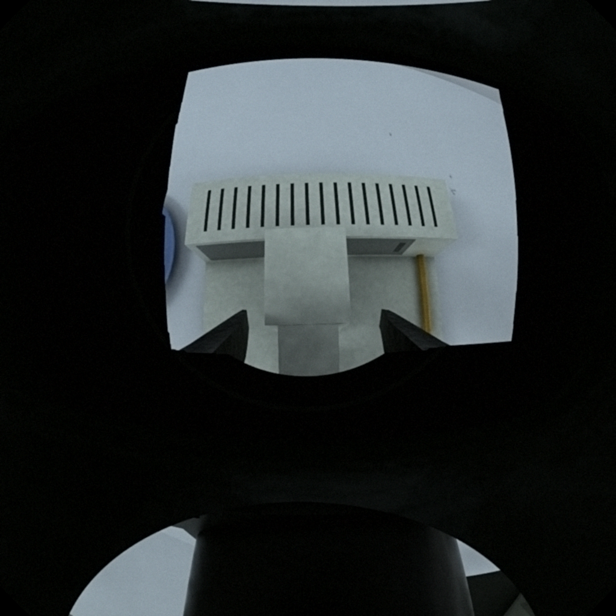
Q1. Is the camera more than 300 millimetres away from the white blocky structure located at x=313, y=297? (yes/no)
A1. No.

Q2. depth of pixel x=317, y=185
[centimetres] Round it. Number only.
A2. 22

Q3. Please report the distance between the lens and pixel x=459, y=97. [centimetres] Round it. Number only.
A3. 36

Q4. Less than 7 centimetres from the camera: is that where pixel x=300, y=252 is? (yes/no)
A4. No.

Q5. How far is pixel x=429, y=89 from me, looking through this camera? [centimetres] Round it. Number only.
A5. 36

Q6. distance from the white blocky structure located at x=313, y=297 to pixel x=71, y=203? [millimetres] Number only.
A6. 121

